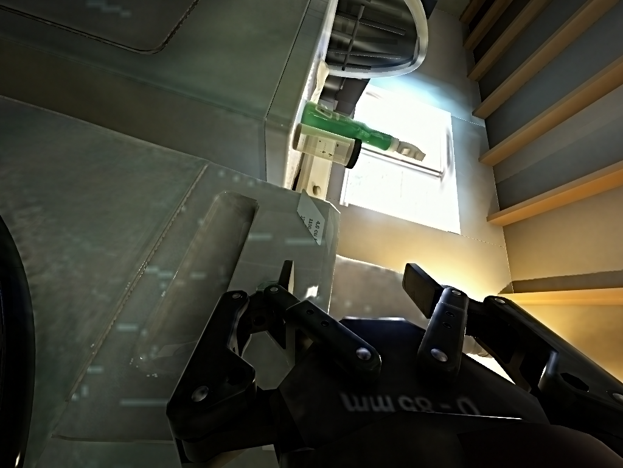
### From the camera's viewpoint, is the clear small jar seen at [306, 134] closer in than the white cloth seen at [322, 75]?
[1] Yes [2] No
[1] Yes

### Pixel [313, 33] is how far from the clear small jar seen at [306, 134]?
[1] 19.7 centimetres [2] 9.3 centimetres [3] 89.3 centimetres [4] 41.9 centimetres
[1] 19.7 centimetres

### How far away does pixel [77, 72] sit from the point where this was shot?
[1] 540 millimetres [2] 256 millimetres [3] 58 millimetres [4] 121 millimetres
[2] 256 millimetres

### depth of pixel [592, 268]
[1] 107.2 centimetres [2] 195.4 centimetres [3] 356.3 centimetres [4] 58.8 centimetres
[1] 107.2 centimetres

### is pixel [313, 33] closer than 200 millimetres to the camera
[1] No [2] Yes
[1] No

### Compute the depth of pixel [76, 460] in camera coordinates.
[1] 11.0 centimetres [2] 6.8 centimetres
[1] 11.0 centimetres

